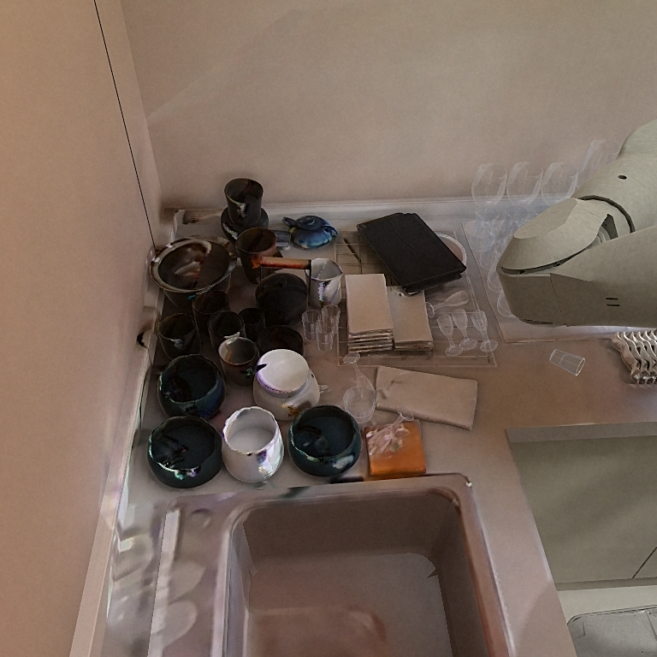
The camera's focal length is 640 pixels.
The distance from the camera to the wine glass at [492, 191] is 1.292 m.
Relative to the camera, the large dark bowl at [214, 261] sits at a depth of 1.282 m.
Of the beige rectangular plate at [367, 306] and the little goblet at [380, 439], the shallower in depth is the little goblet.
The estimated depth of the folded beige napkin at [432, 394] from the camera is 1.063 m.
A string stretched from the surface at [597, 221] to the black tea cup at [181, 340] would measure 0.681 m.
